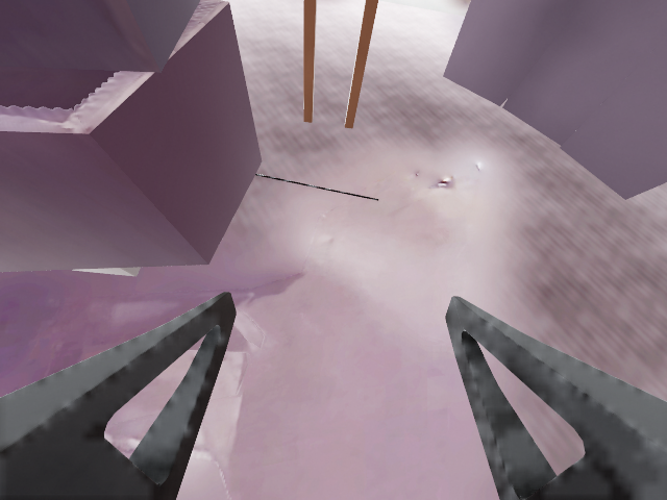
Given 1.4 inches, is the spot at x=139, y=464 nearer the camera than that? Write 1 for yes and 0 for no.
0
Compute the norm of the vector from the spot at x=509, y=335 to the spot at x=77, y=427.
4.2 inches
How far away does the spot at x=622, y=492 sit from the point where this was shot?
1.7 inches
What's nearer the camera in this picture, the spot at x=207, y=310 or the spot at x=90, y=392?
the spot at x=90, y=392
